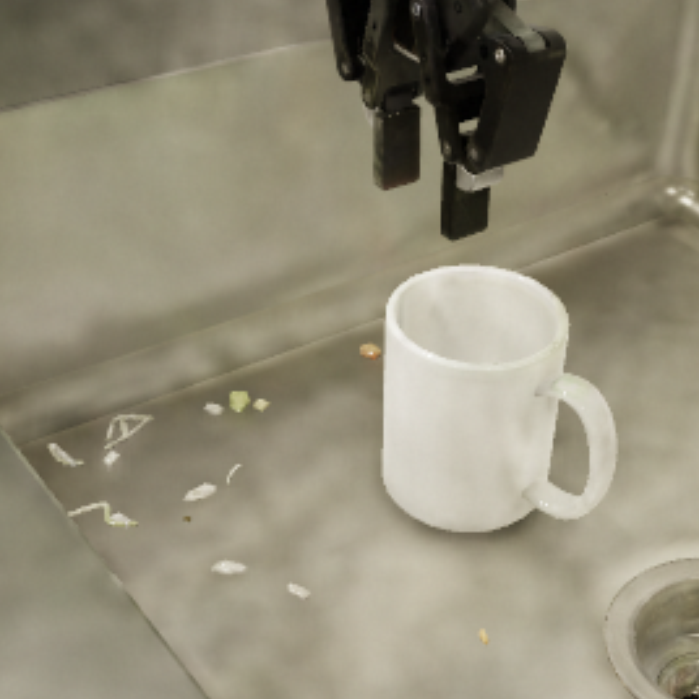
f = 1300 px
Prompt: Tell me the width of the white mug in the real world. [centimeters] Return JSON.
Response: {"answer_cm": 10.4}

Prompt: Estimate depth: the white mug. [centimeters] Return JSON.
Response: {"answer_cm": 64.3}

